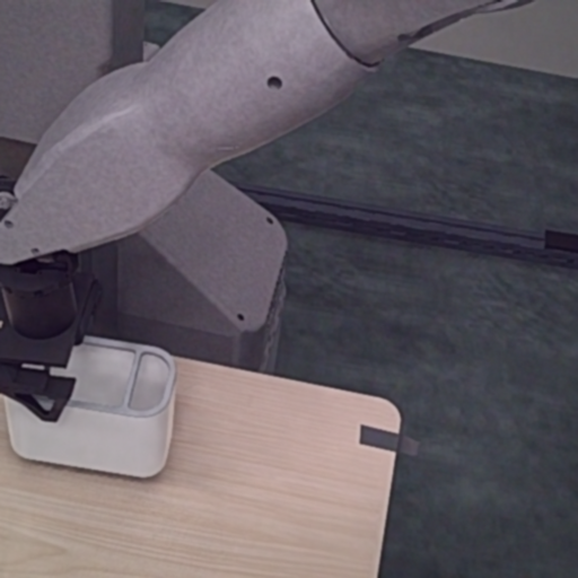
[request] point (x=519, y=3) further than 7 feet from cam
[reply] no
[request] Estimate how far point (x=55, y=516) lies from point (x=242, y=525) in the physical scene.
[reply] roughly 0.6 feet
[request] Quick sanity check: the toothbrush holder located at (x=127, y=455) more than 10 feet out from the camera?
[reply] no
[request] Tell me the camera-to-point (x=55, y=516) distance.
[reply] roughly 4.1 feet
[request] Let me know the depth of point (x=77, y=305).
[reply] roughly 3.8 feet
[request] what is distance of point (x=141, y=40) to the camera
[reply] roughly 4.6 feet
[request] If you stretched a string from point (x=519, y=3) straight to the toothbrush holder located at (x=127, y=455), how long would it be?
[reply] roughly 1.9 feet
